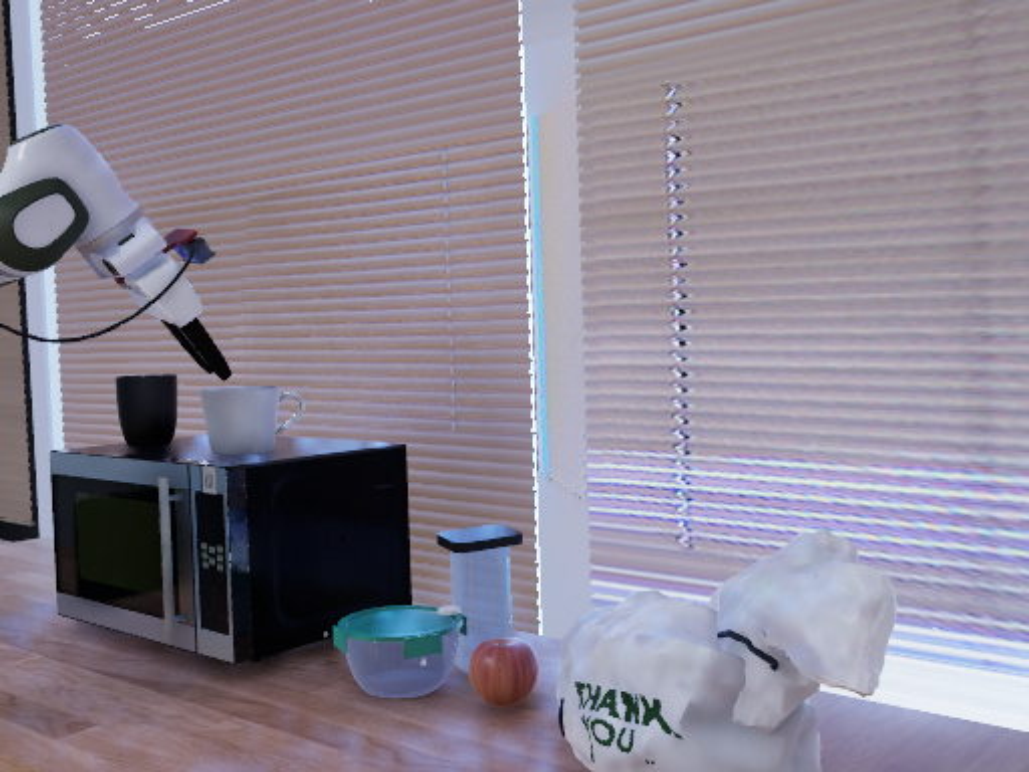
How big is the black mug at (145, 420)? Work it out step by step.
Real size ≈ 9.9 cm
Edges: (145, 376), (145, 445)
Apparent size = 445 - 376 = 69 px
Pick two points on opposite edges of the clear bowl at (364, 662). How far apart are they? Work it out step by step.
Real size ≈ 11.4 cm
Edges: (351, 670), (454, 660)
Apparent size = √((454 - 351)² + (670 - 660)²) = 103 px
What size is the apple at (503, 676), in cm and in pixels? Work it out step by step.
Real size ≈ 7.4 cm
Edges: (503, 637), (503, 707)
Apparent size = 707 - 637 = 70 px
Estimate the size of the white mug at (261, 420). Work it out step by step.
Real size ≈ 12.1 cm
Edges: (204, 420), (296, 420)
Apparent size = 296 - 204 = 92 px
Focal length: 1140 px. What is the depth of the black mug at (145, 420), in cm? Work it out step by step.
Distance from the camera = focal length · real size / apparent size = 1140 · 9.9 / 69 = 163.6 cm
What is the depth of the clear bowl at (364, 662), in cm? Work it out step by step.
Distance from the camera = focal length · real size / apparent size = 1140 · 11.4 / 103 = 126.2 cm
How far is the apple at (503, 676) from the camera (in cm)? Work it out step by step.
Distance from the camera = focal length · real size / apparent size = 1140 · 7.4 / 70 = 120.5 cm
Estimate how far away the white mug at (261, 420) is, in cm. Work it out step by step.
Distance from the camera = focal length · real size / apparent size = 1140 · 12.1 / 92 = 149.9 cm
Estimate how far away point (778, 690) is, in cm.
89.7
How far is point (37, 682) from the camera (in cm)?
137.3
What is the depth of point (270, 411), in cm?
148.7
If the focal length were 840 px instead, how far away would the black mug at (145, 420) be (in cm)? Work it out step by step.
Distance from the camera = focal length · real size / apparent size = 840 · 9.9 / 69 = 120.5 cm
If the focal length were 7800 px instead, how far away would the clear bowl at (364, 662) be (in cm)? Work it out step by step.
Distance from the camera = focal length · real size / apparent size = 7800 · 11.4 / 103 = 863.3 cm
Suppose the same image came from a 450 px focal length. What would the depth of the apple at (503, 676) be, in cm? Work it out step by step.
Distance from the camera = focal length · real size / apparent size = 450 · 7.4 / 70 = 47.6 cm
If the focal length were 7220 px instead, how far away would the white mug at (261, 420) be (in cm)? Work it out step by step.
Distance from the camera = focal length · real size / apparent size = 7220 · 12.1 / 92 = 949.6 cm
